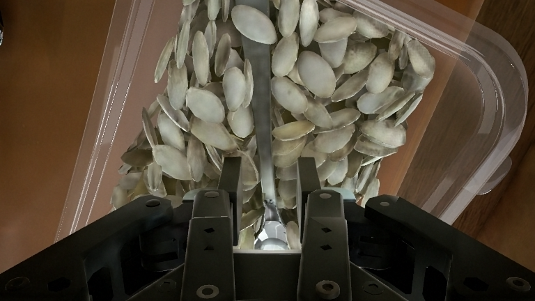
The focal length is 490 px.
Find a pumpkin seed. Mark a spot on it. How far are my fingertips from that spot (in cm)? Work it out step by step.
Where the fingertips would meet: at (269, 179), depth ≈ 20.7 cm
Pumpkin seed: at (257, 26), depth ≈ 18.4 cm
Ahead = object depth − fingertip depth = 18.4 − 20.7 = -2.3 cm
Right of the fingertips ≈ -0.4 cm
Down from the fingertips ≈ -5.9 cm
Distance = √(ahead² + right² + down²) = √((-2.3)² + (-0.4)² + (-5.9)²) = 6.3 cm
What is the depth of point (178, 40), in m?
0.184
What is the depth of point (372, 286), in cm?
11.7
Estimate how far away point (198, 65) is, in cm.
18.0
